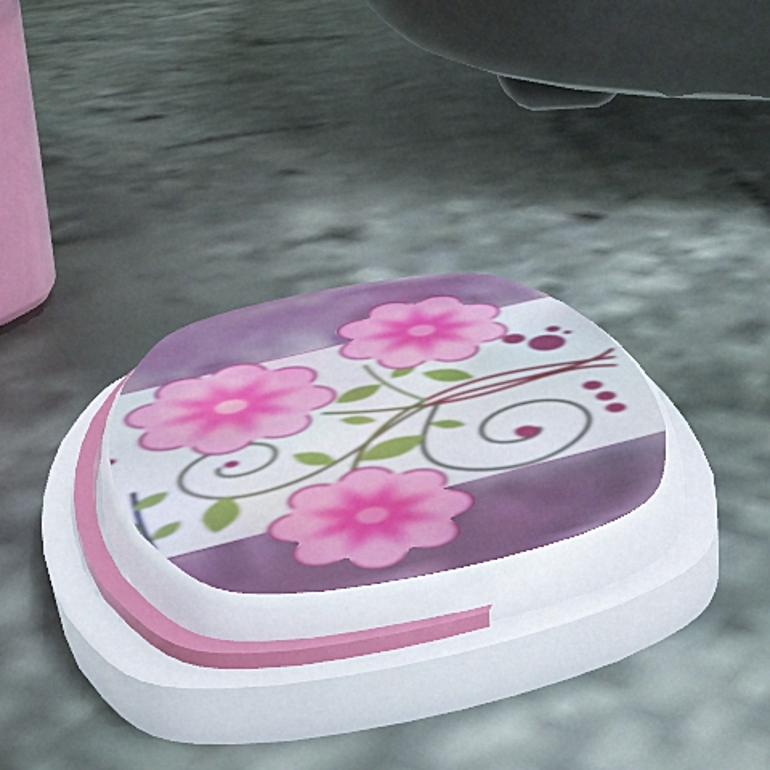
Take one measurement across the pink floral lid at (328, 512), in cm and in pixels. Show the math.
Real size ≈ 14.3 cm
Edge pixels: (50, 575), (692, 432)
Apparent size = sqrt((692 - 50)^2 + (575 - 432)^2) = 658 px
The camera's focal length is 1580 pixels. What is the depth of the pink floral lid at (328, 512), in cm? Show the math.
Distance = focal length * real size / apparent size = 1580 * 14.3 / 658 = 34.3 cm
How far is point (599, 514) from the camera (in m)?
0.323
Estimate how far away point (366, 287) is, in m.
0.441
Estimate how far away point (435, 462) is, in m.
0.347
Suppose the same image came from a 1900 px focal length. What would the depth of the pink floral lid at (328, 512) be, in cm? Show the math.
Distance = focal length * real size / apparent size = 1900 * 14.3 / 658 = 41.3 cm
